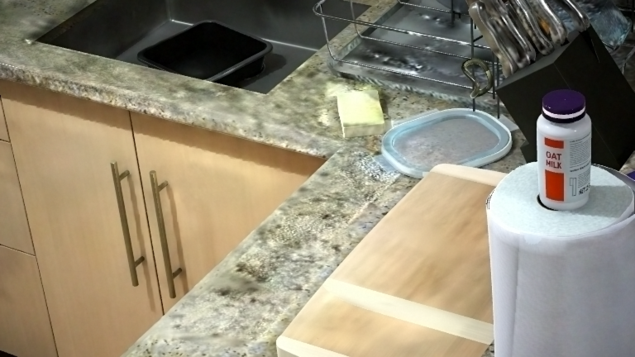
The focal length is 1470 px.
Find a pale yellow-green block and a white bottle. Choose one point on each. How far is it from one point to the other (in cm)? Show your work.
Pale yellow-green block: at (361, 110), depth ≈ 229.3 cm
White bottle: at (570, 187), depth ≈ 133.5 cm
Difference across the image ≈ 19.7 cm
Depth difference = 229.3 − 133.5 = 95.8 cm
Total distance = √(difference across the image² + depth difference²) = √(19.7² + 95.8²) = 97.8 cm
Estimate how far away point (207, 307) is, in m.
1.929
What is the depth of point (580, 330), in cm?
136.4
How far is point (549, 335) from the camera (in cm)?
136.1
